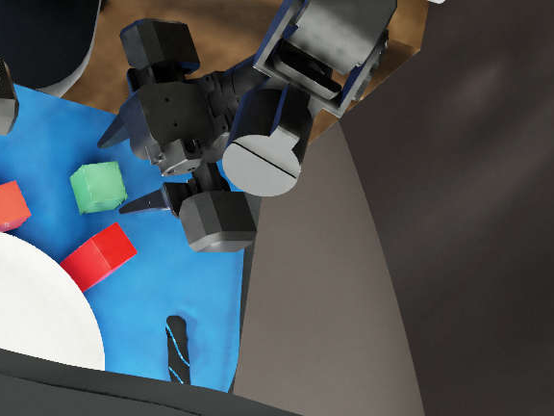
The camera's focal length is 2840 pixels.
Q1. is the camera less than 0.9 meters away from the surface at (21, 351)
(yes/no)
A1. no

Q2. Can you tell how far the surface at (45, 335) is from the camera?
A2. approximately 2.18 meters

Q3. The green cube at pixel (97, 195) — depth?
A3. approximately 2.22 meters

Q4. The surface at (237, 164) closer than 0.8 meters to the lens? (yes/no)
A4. no

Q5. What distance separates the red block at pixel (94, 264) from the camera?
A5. approximately 2.18 meters

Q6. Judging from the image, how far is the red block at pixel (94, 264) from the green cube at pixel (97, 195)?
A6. approximately 0.07 meters

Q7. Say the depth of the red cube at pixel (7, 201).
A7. approximately 2.18 meters

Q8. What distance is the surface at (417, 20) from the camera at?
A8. approximately 2.82 meters

